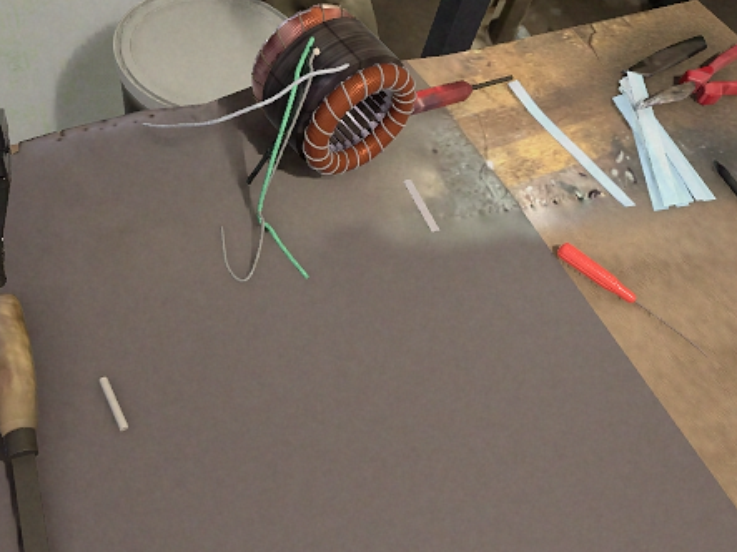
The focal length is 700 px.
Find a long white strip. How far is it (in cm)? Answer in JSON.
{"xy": [604, 177], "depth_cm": 65.9}
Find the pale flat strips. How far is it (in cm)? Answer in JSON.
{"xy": [682, 165], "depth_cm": 68.7}
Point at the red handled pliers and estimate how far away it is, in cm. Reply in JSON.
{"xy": [687, 78], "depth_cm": 74.9}
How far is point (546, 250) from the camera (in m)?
0.593
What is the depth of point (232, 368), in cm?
47.5
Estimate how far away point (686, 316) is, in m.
0.585
